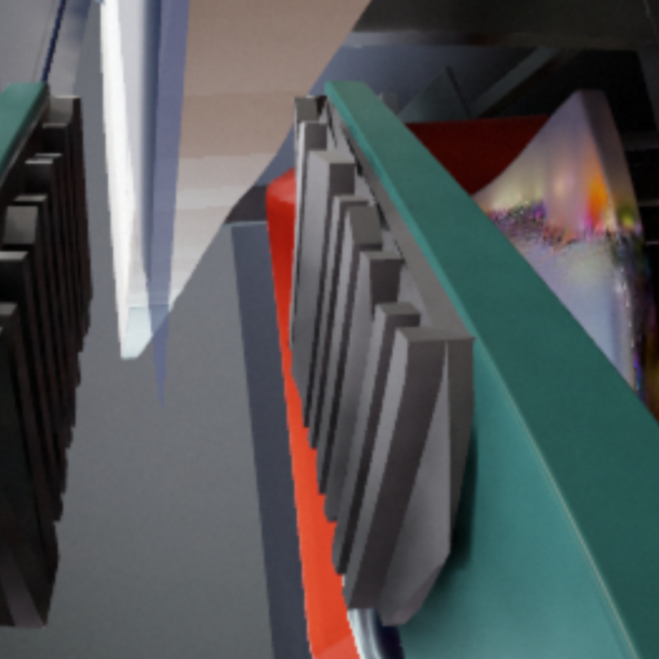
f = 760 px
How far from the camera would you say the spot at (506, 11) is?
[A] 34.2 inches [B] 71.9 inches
[A]
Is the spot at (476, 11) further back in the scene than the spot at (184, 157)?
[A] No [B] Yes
[B]
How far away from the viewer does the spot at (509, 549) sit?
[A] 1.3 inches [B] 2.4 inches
[A]
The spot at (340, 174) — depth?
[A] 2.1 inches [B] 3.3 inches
[A]
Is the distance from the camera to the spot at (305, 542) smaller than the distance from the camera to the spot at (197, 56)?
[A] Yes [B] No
[B]
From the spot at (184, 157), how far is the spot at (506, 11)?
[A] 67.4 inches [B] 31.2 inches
[B]
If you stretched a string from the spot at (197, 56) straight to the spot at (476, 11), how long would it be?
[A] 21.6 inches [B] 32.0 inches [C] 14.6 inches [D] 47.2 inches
[B]
